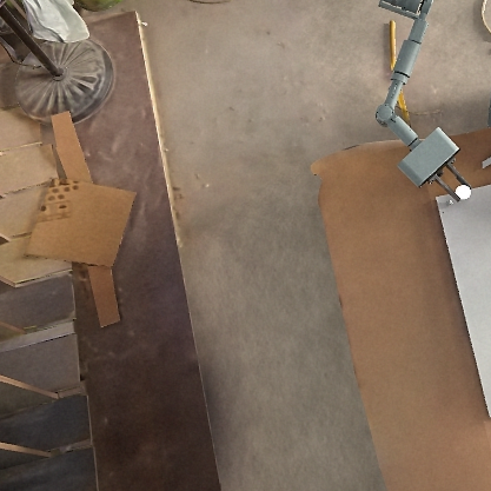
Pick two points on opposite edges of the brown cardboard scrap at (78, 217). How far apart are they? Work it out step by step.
Real size ≈ 36.2 cm
Opposite edges: (39, 213), (127, 224)
Size in the image = √((127 - 39)² + (224 - 213)²) = 89 px
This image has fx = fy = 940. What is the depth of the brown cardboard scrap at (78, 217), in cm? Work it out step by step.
Distance from the camera = focal length · real size / size in the image = 940 · 36.2 / 89 = 382.3 cm
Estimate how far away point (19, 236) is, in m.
3.670
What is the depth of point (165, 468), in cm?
327.9
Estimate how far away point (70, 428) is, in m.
3.359
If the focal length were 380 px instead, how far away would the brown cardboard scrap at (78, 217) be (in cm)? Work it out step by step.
Distance from the camera = focal length · real size / size in the image = 380 · 36.2 / 89 = 154.6 cm
